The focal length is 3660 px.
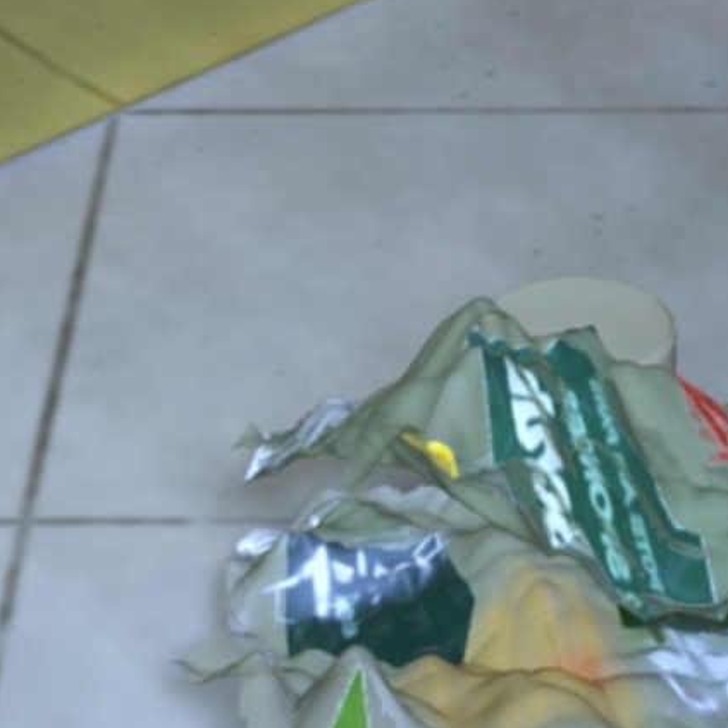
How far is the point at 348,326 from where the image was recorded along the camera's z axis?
51.7cm

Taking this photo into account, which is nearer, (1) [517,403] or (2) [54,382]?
(1) [517,403]

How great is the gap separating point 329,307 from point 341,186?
0.110 ft

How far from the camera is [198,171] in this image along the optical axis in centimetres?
55.4

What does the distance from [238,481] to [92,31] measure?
0.129m

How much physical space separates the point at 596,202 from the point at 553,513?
0.118 metres

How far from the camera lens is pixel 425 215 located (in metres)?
0.541

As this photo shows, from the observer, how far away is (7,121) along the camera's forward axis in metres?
0.569

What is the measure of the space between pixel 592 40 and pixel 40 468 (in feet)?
0.461

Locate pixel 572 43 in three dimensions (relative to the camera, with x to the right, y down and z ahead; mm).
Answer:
(33, -51, 584)

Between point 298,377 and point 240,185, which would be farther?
point 240,185

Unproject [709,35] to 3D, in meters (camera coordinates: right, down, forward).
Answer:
(0.055, -0.053, 0.585)

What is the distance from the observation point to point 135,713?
445 mm

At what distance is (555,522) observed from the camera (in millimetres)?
434

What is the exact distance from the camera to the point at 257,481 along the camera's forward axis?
0.486 meters

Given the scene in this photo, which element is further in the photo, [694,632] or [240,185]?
[240,185]

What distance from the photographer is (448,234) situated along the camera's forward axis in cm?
53.7
